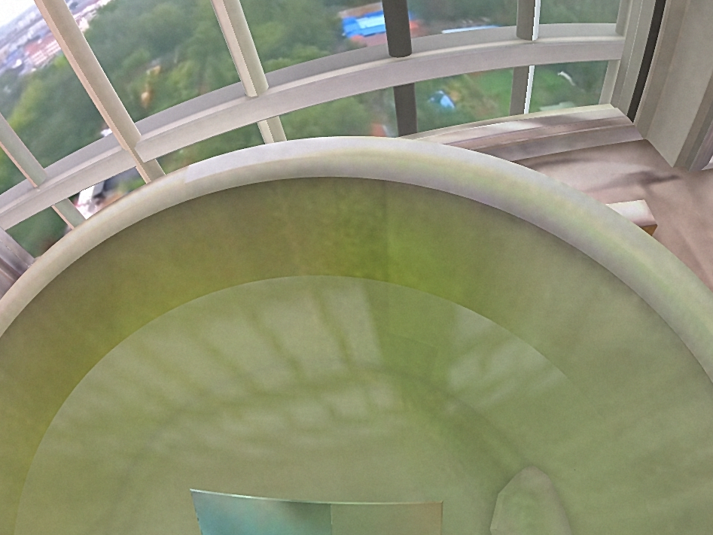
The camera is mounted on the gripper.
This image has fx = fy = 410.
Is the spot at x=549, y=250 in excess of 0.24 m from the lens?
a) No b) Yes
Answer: a) No
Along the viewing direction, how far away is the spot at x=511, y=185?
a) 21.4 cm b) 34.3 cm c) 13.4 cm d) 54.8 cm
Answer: c) 13.4 cm
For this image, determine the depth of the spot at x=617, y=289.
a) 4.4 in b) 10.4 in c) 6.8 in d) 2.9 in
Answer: a) 4.4 in
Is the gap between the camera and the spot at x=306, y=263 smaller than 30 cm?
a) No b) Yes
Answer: b) Yes
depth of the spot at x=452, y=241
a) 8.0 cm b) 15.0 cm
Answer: b) 15.0 cm
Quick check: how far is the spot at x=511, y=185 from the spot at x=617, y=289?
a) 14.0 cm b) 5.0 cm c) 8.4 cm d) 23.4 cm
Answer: b) 5.0 cm
